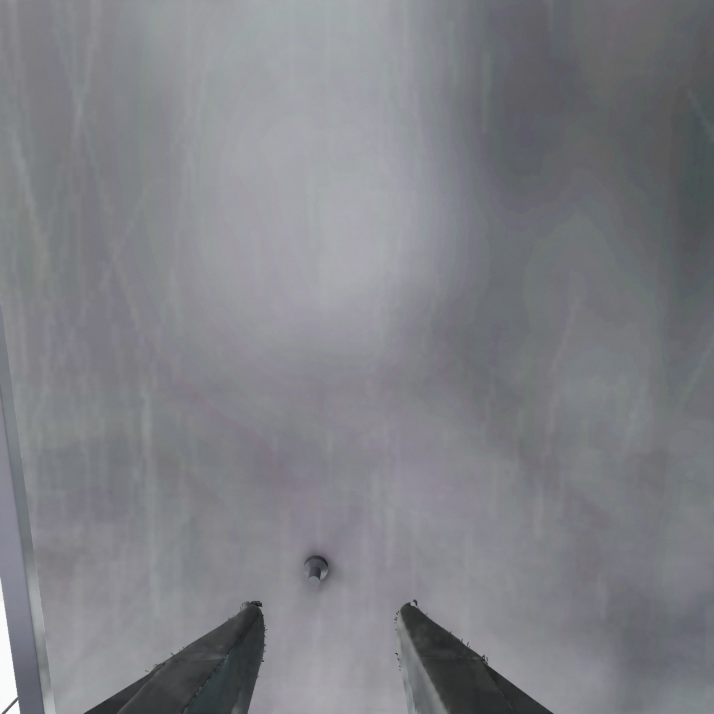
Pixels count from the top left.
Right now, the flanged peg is 4.5 cm from the gripper tips.
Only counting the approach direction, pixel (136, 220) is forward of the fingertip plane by 4.5 cm.
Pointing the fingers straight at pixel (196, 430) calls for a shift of 4.7 cm left and 3.3 cm up.
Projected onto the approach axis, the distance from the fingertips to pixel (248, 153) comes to 4.5 cm.
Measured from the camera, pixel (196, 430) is 14.4 cm away.
